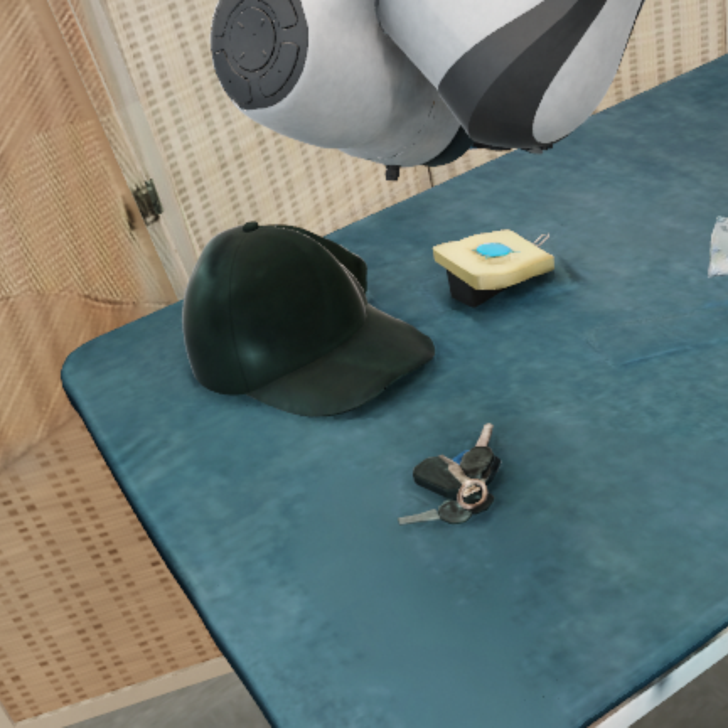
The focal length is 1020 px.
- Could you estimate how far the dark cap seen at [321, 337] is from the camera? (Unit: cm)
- About 94.1 centimeters.
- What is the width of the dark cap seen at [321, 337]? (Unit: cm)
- About 24.0 centimeters.
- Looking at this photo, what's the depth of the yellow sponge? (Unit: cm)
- About 101.5 centimeters.
